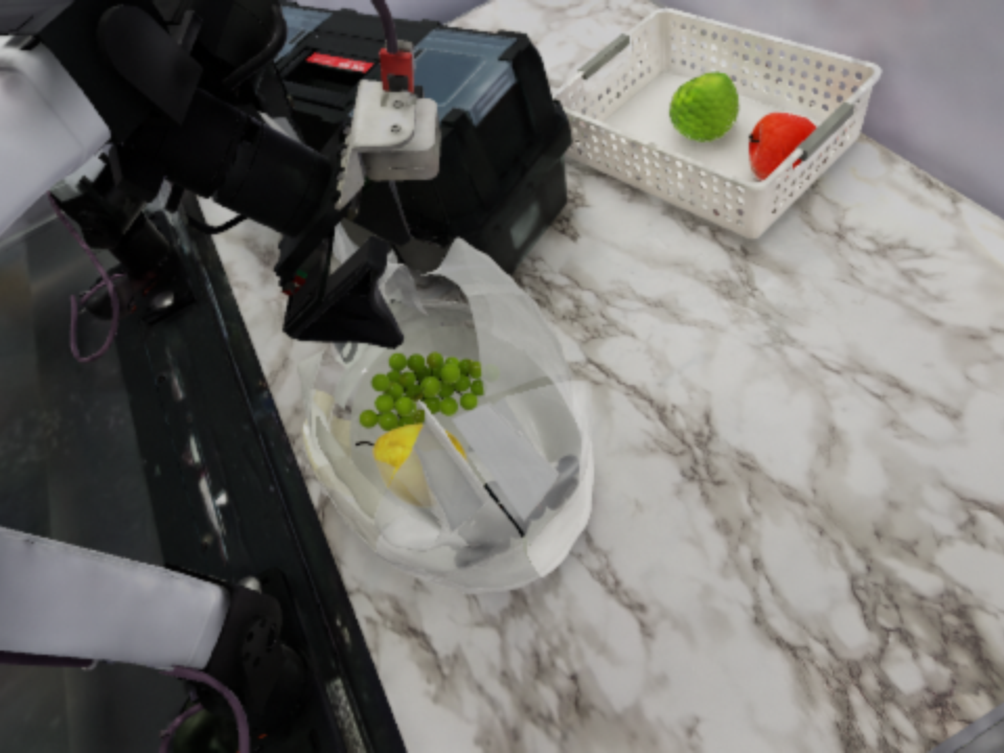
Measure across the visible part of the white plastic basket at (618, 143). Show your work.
Real size ~ 29.8 cm
Edge pixels: (596, 55), (834, 161)
Size in the image = sqrt((834 - 596)**2 + (161 - 55)**2) = 261 px
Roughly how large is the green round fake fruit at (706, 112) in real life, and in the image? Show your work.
Real size ~ 7.2 cm
Edge pixels: (690, 79), (719, 137)
Size in the image = sqrt((719 - 690)**2 + (137 - 79)**2) = 65 px
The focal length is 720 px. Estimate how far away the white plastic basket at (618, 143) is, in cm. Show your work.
Depth = focal length * real size / size in the image = 720 * 29.8 / 261 = 82.2 cm
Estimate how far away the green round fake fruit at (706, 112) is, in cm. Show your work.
Depth = focal length * real size / size in the image = 720 * 7.2 / 65 = 79.8 cm
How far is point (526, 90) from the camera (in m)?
0.69
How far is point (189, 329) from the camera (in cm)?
89.0
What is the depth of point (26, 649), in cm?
35.7
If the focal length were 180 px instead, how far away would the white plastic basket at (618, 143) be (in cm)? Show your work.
Depth = focal length * real size / size in the image = 180 * 29.8 / 261 = 20.6 cm
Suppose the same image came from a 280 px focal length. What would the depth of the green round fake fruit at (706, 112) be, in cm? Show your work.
Depth = focal length * real size / size in the image = 280 * 7.2 / 65 = 31.0 cm
